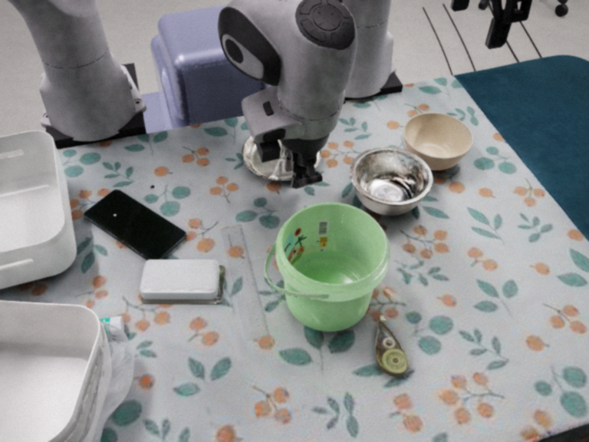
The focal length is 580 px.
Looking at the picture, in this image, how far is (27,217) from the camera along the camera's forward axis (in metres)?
0.91

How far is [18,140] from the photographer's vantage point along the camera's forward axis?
90.0cm

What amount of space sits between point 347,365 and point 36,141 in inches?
23.36

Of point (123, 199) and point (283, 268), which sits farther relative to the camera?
point (123, 199)

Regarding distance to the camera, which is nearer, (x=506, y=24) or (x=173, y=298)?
(x=506, y=24)

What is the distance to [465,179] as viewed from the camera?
0.98 m

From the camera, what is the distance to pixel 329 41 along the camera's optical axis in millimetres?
632

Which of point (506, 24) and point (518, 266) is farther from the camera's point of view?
point (518, 266)

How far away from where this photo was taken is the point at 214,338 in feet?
2.55

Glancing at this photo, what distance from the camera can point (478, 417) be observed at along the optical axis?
0.71 m

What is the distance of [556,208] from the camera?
944 millimetres

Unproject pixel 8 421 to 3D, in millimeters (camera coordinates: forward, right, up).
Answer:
(677, -336, -236)

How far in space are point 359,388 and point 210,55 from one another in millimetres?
747

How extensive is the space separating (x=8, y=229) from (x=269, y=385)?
1.578 feet

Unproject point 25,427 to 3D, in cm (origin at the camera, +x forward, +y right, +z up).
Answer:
(67.3, -31.4, -24.1)

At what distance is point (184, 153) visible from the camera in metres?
1.01

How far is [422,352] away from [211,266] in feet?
1.04
